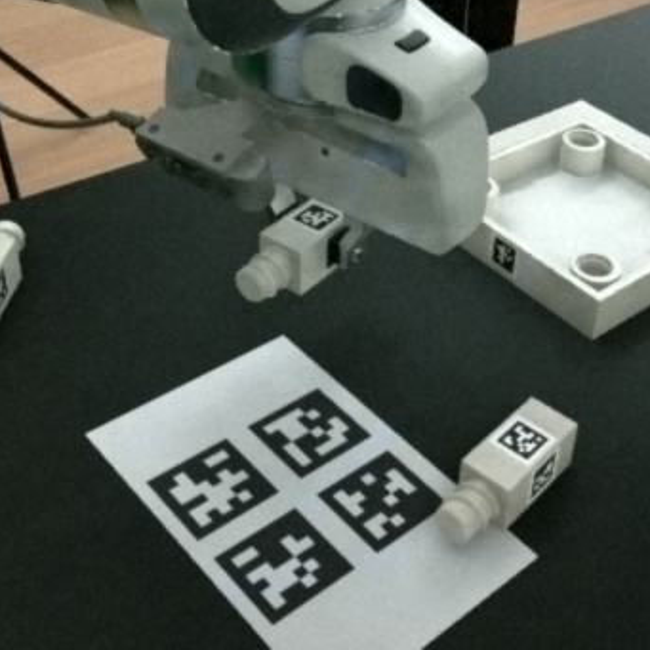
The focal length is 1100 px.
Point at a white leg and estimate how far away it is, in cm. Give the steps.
Position in the image: (286, 256)
Edges: (272, 225), (314, 284)
Size in pixels = √((314 − 272)² + (284 − 225)²) = 72 px
Real size ≈ 4.1 cm
Depth = focal length × real size ÷ size in pixels = 1100 × 4.1 ÷ 72 = 62.6 cm
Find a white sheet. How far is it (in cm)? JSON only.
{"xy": [290, 498], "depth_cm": 55.6}
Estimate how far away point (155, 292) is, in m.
0.68
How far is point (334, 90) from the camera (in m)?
0.53
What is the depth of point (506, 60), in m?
1.00
